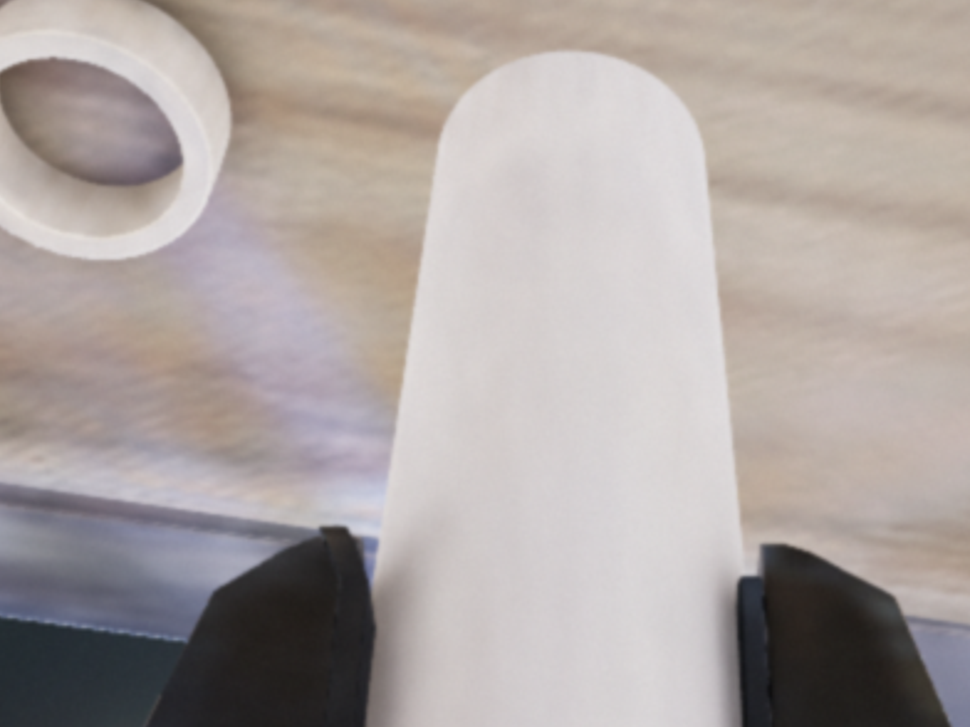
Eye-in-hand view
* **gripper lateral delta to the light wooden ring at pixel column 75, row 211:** 8.2 cm to the left
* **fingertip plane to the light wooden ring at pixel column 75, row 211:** 13.2 cm
